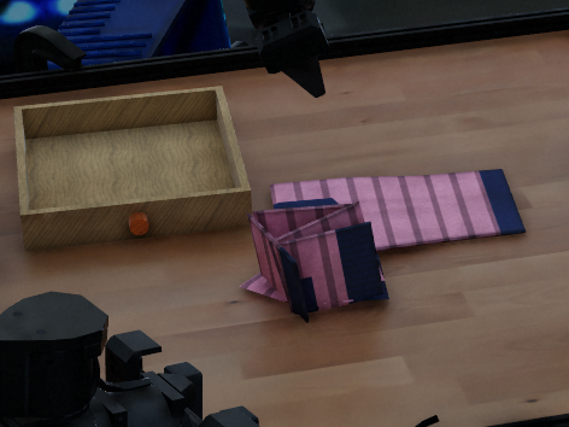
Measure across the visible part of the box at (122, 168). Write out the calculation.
True span ≈ 21.5 cm
Edges: (18, 179), (240, 156)
Apparent span = √((240 - 18)² + (179 - 156)²) = 223 px
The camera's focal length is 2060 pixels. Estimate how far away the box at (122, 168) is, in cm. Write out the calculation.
Depth = focal length × true span / apparent span = 2060 × 21.5 / 223 = 198.6 cm
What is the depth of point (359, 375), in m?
1.73
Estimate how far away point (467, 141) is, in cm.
210.6
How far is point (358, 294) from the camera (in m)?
1.82
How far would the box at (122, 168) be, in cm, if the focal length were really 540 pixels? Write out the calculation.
Depth = focal length × true span / apparent span = 540 × 21.5 / 223 = 52.1 cm
